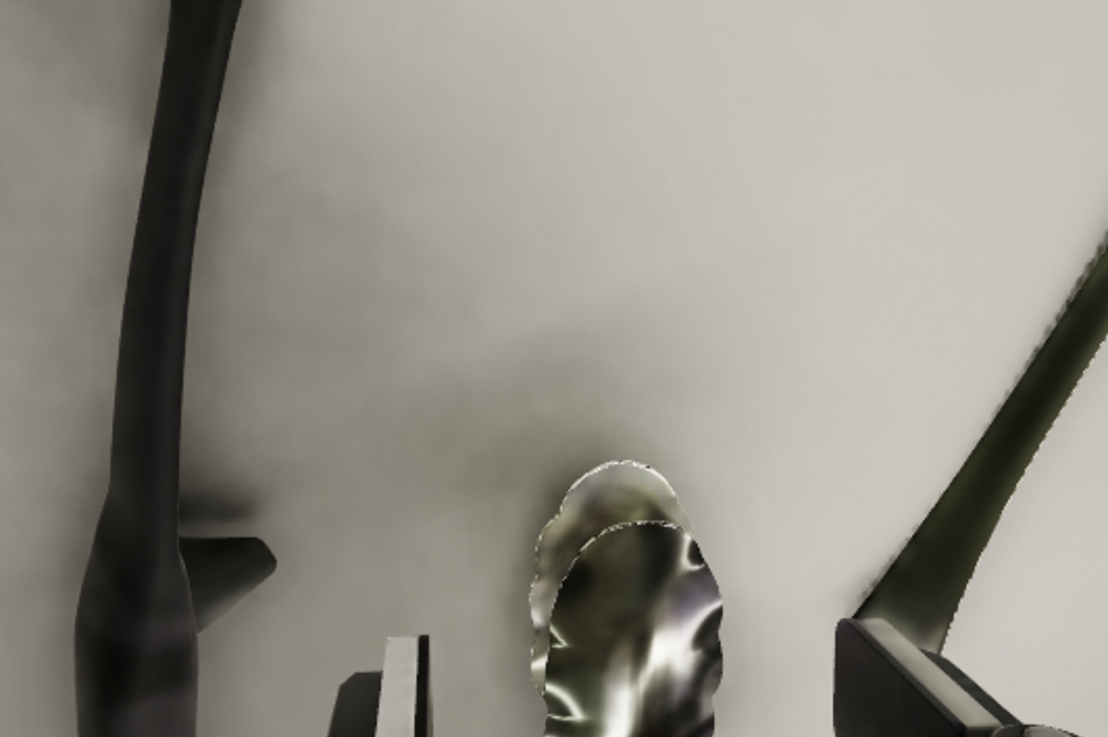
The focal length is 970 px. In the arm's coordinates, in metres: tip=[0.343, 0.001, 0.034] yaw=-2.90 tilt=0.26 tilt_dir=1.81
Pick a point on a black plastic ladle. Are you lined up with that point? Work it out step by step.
Black plastic ladle: pixel (132, 636)
Going straight down, the gripper lands at: (604, 589)
Offset right in the picture ~ -0.087 m
Offset up in the picture ~ -0.003 m
Picture right, in the arm's axes = (cos(yaw), sin(yaw)) = (cos(-2.90), sin(-2.90)) = (-0.971, -0.239)
Picture up, in the arm's axes = (-sin(yaw), cos(yaw)) = (0.239, -0.971)
Move = offset right * picture right + offset up * picture up = -0.087 * (-0.971, -0.239) + (-0.003) * (0.239, -0.971) = (0.084, 0.024) m
Target = tip + move = (0.343, 0.001) + (0.084, 0.024) = (0.427, 0.025) m
Distance to move = sqrt(0.084**2 + 0.024**2) = 0.087 m
Lined up (within 0.02 m)? 0.087 >= 0.02, so no
